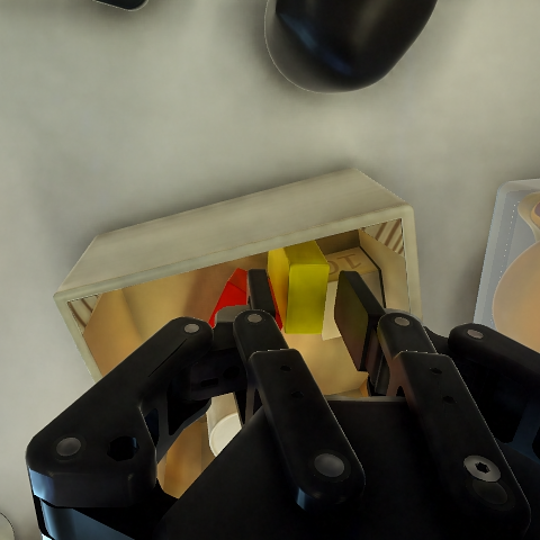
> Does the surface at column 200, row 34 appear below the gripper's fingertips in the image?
no
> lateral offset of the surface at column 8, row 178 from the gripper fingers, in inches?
5 in to the left
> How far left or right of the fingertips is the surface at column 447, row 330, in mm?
94 mm to the right
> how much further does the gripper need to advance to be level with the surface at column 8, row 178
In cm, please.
about 5 cm
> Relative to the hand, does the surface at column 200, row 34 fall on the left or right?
left
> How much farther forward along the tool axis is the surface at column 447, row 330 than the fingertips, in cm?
about 5 cm
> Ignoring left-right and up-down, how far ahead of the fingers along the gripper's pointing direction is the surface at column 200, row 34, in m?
about 0.05 m
